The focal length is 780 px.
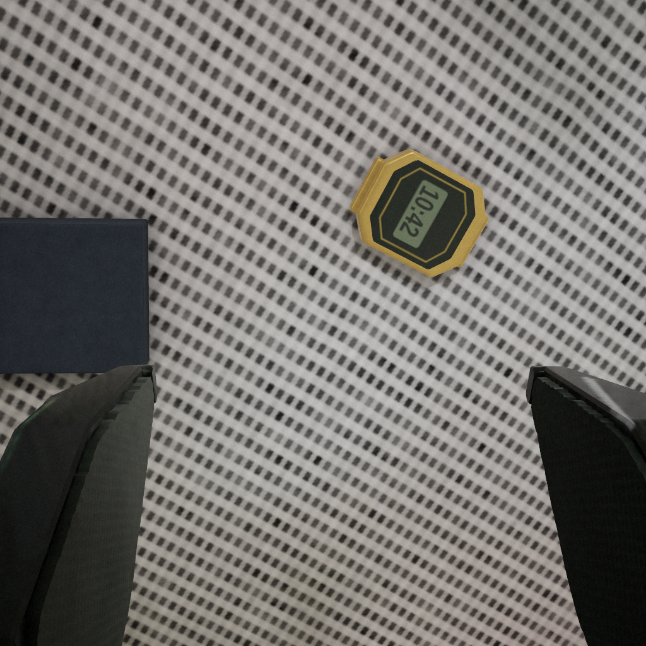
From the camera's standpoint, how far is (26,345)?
231 millimetres

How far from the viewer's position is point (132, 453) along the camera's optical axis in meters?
0.09

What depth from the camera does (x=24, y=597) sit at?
60 mm

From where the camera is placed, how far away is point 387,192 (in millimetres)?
231

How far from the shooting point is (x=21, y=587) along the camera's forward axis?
6.0 centimetres

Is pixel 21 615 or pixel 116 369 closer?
pixel 21 615

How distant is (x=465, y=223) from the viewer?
23.6 centimetres

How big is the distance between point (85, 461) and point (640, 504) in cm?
5.3

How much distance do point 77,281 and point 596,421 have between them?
176mm

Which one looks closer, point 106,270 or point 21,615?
point 21,615

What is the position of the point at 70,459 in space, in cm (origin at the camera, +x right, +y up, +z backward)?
(-2.4, -1.3, -7.3)

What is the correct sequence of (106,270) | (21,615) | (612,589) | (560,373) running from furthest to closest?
(106,270) > (560,373) > (612,589) > (21,615)

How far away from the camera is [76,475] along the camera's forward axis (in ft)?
0.24

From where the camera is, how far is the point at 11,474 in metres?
0.07

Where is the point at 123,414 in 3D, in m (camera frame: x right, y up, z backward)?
(-0.023, -0.010, -0.088)

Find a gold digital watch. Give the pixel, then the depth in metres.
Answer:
[440,211], 0.234 metres

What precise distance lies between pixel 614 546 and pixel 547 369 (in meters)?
0.03
